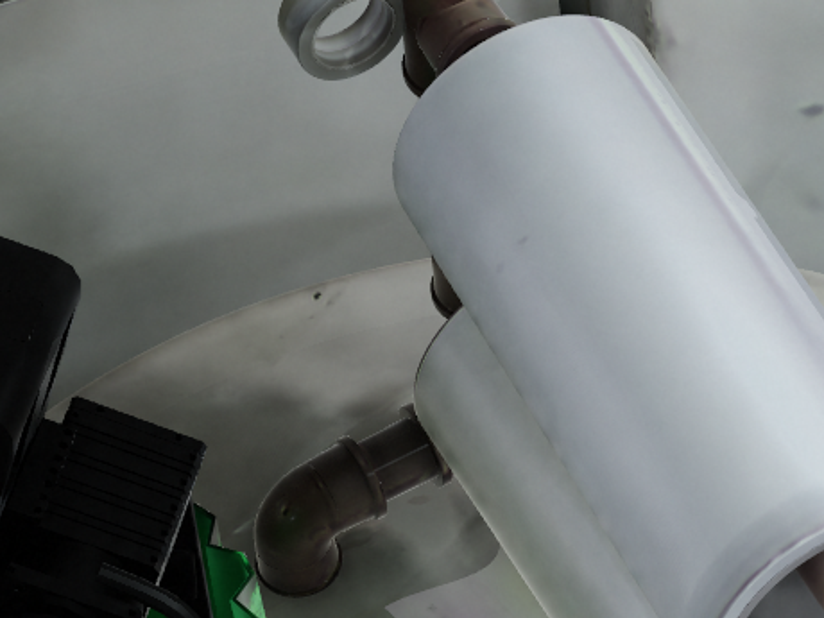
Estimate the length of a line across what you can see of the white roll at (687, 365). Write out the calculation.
Physical size: about 9.7 cm
Opposite edges: (556, 453), (808, 285)
Size in the image = sqrt((808 - 556)^2 + (453 - 285)^2) = 303 px
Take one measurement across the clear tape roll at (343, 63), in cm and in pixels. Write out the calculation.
Physical size: about 4.1 cm
Opposite edges: (284, 40), (399, 40)
Size in the image = 399 - 284 = 115 px
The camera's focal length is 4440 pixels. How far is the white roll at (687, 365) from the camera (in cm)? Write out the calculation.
Depth = focal length * physical size / size in the image = 4440 * 9.7 / 303 = 142.1 cm
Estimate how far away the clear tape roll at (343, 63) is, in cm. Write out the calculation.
Depth = focal length * physical size / size in the image = 4440 * 4.1 / 115 = 158.3 cm
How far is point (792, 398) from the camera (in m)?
1.370
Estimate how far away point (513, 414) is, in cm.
154.0
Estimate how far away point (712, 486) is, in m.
1.361
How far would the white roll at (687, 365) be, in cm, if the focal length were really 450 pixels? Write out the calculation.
Depth = focal length * physical size / size in the image = 450 * 9.7 / 303 = 14.4 cm
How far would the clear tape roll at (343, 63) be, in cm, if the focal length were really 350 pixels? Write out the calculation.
Depth = focal length * physical size / size in the image = 350 * 4.1 / 115 = 12.5 cm
